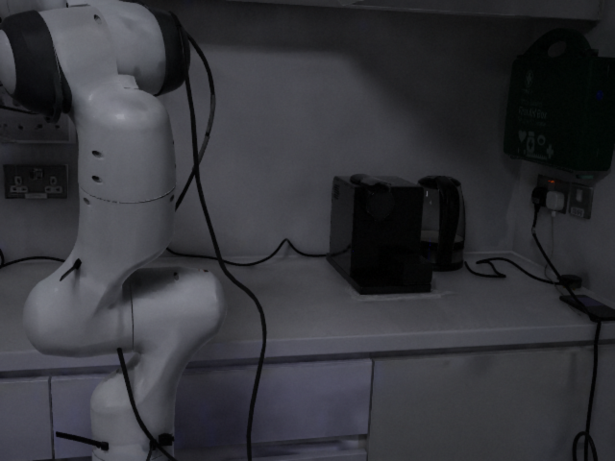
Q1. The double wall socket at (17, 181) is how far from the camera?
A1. ~1.64 m

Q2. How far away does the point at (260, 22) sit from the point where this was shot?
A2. ~1.68 m

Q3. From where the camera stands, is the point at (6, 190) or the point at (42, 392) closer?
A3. the point at (42, 392)

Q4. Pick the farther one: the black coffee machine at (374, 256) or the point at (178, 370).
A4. the black coffee machine at (374, 256)

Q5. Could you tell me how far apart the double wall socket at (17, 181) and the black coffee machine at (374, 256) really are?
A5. ~0.89 m

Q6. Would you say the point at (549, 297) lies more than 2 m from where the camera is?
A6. no

